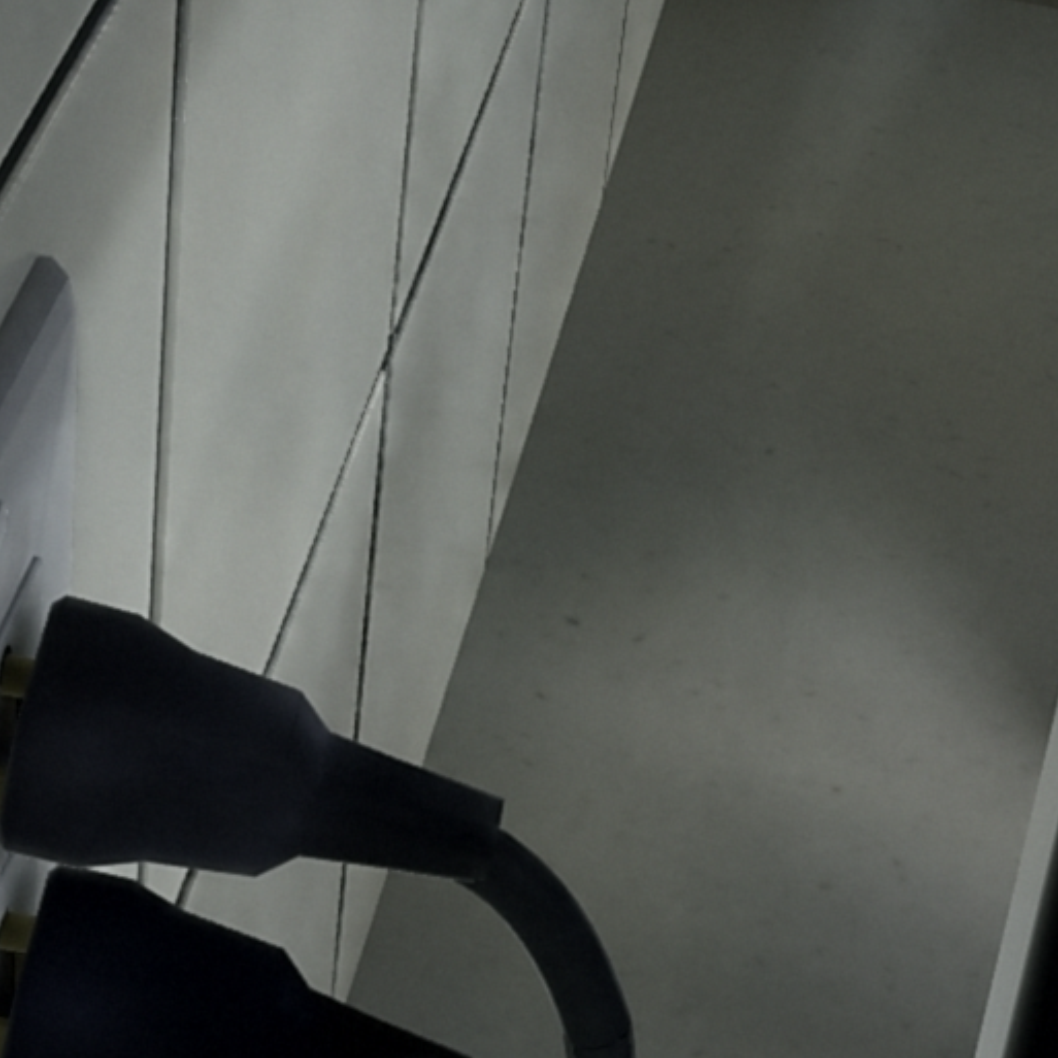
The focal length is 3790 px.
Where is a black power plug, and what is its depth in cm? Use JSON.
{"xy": [159, 1040], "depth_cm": 44.9}
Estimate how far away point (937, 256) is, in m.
1.211
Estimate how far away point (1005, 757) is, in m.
1.015
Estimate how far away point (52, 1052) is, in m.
0.448
